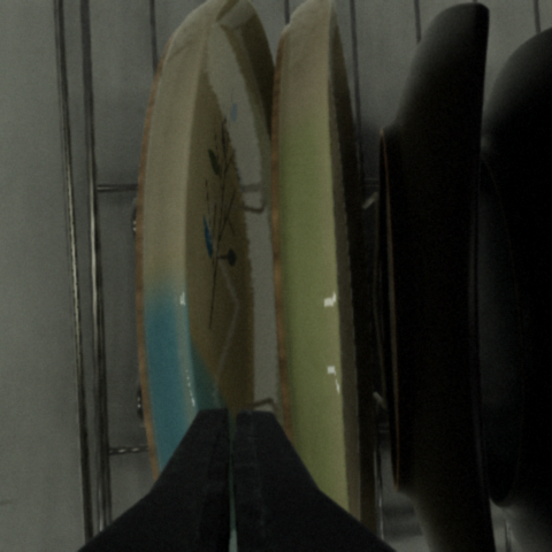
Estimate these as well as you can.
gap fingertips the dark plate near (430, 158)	148 mm
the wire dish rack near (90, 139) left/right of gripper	Left
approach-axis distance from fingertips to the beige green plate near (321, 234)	83 mm
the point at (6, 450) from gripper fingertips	299 mm
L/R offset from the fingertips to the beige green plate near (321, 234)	Right by 19 mm
